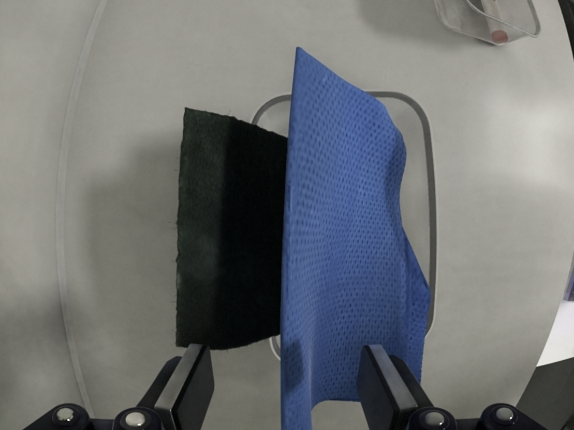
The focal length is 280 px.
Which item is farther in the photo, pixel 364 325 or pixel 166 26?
pixel 166 26

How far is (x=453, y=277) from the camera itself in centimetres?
21.7

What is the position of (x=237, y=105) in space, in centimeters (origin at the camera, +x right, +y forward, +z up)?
(-3.7, 19.8, 8.2)

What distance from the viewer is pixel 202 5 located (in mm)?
187

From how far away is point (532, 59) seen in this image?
19.7cm

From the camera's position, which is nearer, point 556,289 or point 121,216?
point 121,216

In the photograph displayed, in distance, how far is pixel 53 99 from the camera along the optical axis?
166 millimetres

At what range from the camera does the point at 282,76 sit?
197 mm

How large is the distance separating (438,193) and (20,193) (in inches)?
13.25

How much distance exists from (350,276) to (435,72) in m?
0.19

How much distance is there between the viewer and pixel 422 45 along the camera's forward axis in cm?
19.5

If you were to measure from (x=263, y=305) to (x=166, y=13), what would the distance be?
24.7 centimetres

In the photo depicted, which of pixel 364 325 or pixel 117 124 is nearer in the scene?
pixel 364 325

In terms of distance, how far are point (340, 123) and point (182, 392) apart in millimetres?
131

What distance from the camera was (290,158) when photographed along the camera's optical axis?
0.339 feet

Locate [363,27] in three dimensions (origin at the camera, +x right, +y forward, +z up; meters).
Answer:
(0.064, 0.193, 0.156)

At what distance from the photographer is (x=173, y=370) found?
76 millimetres
